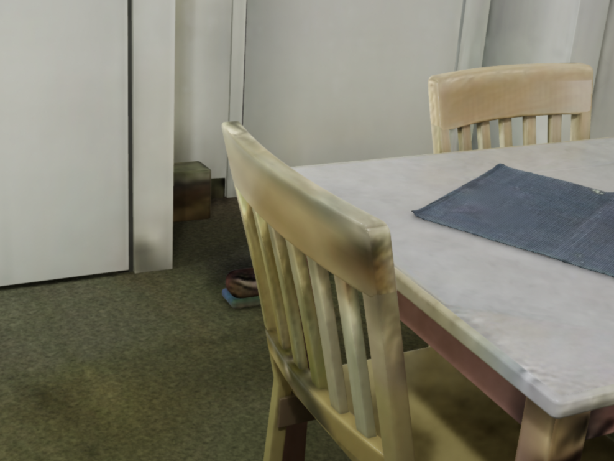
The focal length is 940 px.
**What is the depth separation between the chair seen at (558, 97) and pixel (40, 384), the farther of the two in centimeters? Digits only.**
38

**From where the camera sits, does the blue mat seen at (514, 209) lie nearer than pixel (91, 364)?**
yes

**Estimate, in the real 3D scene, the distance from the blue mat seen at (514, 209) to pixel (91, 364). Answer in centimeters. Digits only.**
133

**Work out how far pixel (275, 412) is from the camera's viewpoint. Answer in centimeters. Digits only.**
154

